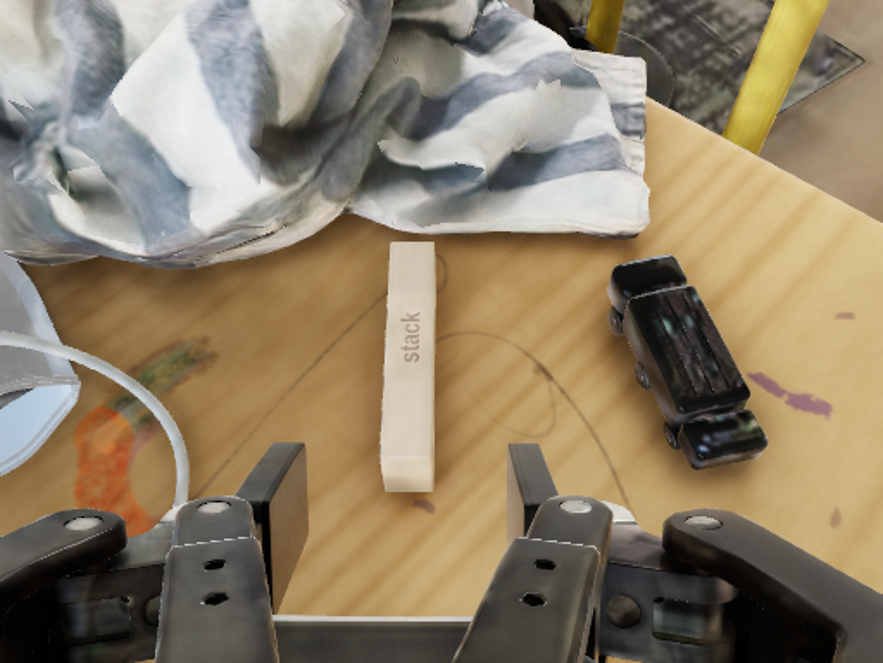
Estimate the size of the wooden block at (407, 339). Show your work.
Actual span: about 7.8 cm
Edges: (407, 241), (407, 492)
Span in the image = 492 - 241 = 251 px
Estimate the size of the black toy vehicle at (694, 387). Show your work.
Actual span: about 6.9 cm
Edges: (630, 260), (733, 464)
Span in the image = sqrt((733 - 630)^2 + (464 - 260)^2) = 229 px
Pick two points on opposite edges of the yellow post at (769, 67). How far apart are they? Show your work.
Actual span: about 6.3 cm
Edges: (752, 59), (792, 78)
Span in the image = sqrt((792 - 752)^2 + (78 - 59)^2) = 44 px
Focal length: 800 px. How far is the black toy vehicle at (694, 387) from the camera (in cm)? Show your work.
Distance from the camera = focal length * actual span / span in the image = 800 * 6.9 / 229 = 24.1 cm
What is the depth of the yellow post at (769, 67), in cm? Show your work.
Distance from the camera = focal length * actual span / span in the image = 800 * 6.3 / 44 = 114.5 cm
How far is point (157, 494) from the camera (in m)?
0.235
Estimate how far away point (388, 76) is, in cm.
27.3
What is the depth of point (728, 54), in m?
1.800
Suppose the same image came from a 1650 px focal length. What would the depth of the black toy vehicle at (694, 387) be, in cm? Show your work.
Distance from the camera = focal length * actual span / span in the image = 1650 * 6.9 / 229 = 49.7 cm
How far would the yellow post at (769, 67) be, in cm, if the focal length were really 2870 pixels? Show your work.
Distance from the camera = focal length * actual span / span in the image = 2870 * 6.3 / 44 = 410.9 cm
